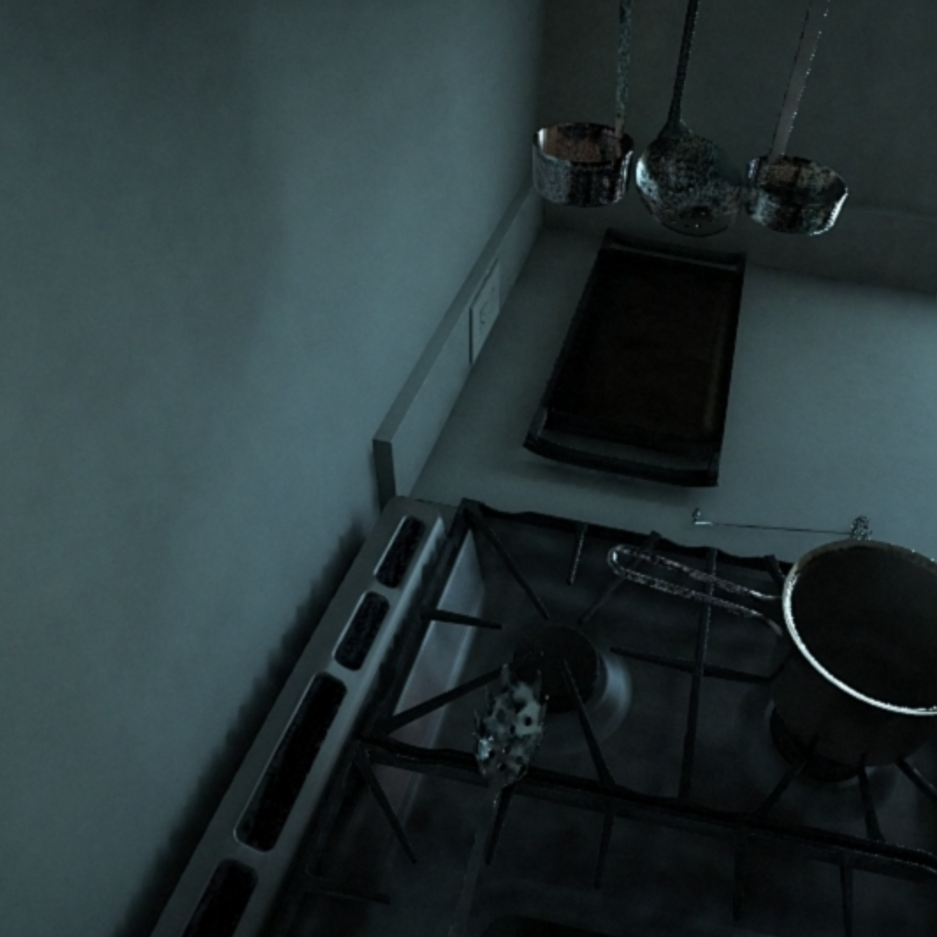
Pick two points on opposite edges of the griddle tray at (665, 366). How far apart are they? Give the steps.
True size ≈ 21.8 cm
Edge pixels: (562, 342), (731, 373)
Size in the image = √((731 - 562)² + (373 - 342)²) = 172 px
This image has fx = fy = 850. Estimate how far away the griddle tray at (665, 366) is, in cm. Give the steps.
Depth = focal length × true size / size in the image = 850 × 21.8 / 172 = 107.7 cm
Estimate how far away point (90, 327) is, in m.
0.40
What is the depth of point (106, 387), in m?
0.41
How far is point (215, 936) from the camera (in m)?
0.53
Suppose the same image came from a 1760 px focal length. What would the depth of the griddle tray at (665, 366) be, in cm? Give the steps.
Depth = focal length × true size / size in the image = 1760 × 21.8 / 172 = 223.1 cm
